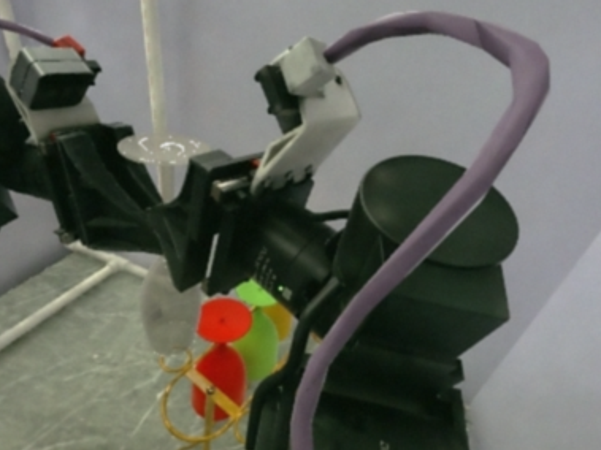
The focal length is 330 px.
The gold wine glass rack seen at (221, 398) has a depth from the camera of 35.5 cm.
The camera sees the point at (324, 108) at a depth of 16.5 cm.
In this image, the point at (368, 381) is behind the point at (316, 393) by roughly 5.2 cm.
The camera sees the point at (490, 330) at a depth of 9.9 cm.
